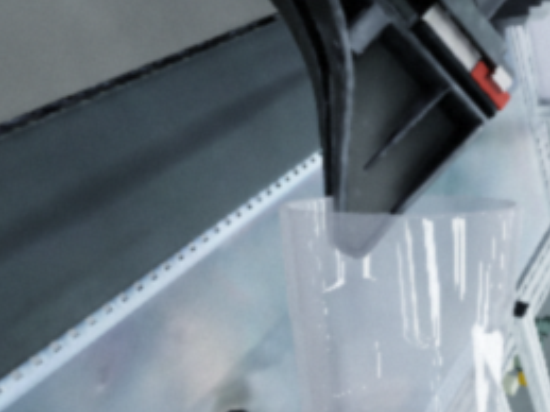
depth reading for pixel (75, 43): 13 inches
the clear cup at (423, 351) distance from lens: 5 inches
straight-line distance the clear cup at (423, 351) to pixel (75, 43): 11 inches
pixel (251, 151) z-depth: 16 inches
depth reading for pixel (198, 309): 15 inches
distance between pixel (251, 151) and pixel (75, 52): 5 inches
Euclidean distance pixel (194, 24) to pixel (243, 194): 5 inches
